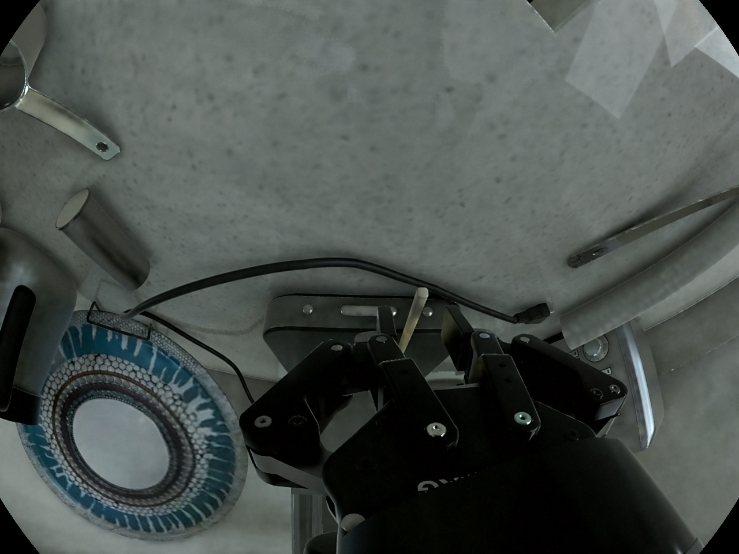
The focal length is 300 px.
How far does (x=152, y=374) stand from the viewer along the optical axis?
0.323 metres

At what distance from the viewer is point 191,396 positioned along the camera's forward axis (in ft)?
1.152

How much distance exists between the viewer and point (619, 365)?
0.850 ft

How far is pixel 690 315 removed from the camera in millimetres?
327

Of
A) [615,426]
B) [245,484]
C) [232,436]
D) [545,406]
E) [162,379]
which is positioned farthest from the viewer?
[245,484]

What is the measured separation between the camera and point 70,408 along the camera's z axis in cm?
24.8

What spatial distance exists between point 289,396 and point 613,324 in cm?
32.4

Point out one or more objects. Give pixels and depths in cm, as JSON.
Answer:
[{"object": "wooden stick", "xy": [414, 311], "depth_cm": 17.7}, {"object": "black power cord", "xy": [543, 313], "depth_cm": 26.6}, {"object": "metal cylinder", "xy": [107, 240], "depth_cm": 14.0}]

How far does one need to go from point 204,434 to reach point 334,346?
0.396m

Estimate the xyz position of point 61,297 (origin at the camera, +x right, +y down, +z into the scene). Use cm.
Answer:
(-32.2, 2.1, 18.9)

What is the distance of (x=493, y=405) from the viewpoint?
3.08 inches

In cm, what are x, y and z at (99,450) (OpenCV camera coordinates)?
(-41.8, 26.9, 26.5)

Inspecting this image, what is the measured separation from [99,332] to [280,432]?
415mm

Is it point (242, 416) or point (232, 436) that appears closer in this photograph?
point (242, 416)

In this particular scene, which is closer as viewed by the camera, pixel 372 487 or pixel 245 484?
pixel 372 487

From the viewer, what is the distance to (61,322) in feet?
0.632

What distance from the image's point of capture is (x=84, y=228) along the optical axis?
120mm

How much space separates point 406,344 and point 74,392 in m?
0.477
